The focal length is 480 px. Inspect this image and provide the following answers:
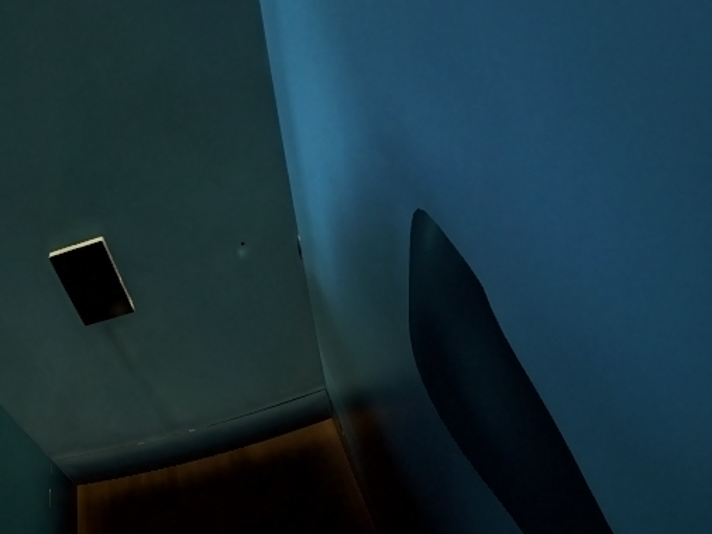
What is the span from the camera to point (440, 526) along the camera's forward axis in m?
0.30

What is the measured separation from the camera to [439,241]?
18.9 centimetres

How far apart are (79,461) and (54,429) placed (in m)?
0.10

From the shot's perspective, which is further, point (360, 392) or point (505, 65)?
point (360, 392)

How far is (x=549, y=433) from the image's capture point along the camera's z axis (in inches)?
5.46

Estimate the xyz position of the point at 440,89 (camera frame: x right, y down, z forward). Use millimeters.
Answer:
(29, -60, 154)

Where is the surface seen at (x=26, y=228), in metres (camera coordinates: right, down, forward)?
(-0.380, -0.048, 0.468)

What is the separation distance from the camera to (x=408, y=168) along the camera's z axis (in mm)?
203

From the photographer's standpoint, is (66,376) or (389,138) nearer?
(389,138)

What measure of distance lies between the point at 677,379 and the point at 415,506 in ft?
1.09

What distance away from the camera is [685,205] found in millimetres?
74

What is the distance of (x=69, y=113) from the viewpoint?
1.381ft

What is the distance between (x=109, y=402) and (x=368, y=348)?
50.2 cm

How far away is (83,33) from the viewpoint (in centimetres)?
38.2

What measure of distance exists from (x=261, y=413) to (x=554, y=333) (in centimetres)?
74.1

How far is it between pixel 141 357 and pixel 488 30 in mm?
649

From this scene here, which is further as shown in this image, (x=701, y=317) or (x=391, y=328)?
(x=391, y=328)

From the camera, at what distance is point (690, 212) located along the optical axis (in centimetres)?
7.3

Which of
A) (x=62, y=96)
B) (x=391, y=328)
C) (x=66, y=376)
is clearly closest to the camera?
(x=391, y=328)

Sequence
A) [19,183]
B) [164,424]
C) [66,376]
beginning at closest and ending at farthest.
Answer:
[19,183], [66,376], [164,424]

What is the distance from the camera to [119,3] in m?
0.38

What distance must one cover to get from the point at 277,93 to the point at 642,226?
45.6 centimetres

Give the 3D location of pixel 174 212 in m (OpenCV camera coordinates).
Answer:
(-0.211, -0.065, 0.533)
